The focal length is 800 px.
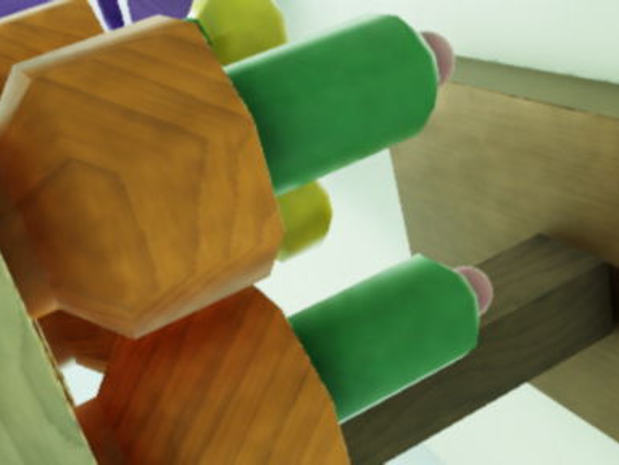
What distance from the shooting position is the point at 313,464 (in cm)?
12.4

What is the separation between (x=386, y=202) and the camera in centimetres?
34.3

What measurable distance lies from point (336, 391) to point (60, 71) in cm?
6.9

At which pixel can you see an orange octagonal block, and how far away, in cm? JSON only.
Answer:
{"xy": [121, 152], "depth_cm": 9.7}

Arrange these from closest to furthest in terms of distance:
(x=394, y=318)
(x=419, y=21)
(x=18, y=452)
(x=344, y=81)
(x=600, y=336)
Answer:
(x=18, y=452) < (x=344, y=81) < (x=394, y=318) < (x=600, y=336) < (x=419, y=21)

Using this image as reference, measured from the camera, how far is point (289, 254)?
0.204m

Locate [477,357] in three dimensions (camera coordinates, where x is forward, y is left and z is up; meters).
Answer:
(0.192, -0.040, -0.030)

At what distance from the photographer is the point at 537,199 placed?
0.714 feet

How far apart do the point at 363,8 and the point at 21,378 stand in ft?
0.763

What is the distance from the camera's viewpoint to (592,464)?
0.283m

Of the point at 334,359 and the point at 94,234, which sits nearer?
the point at 94,234

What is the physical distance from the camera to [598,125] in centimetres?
18.6

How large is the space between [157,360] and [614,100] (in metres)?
0.127

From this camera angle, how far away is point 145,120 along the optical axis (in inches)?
3.92

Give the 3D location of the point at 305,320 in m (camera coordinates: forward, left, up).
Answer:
(0.141, 0.001, -0.015)

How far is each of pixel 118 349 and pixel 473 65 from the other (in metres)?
0.151

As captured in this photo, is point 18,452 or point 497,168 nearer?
point 18,452

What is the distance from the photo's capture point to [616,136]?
7.20 inches
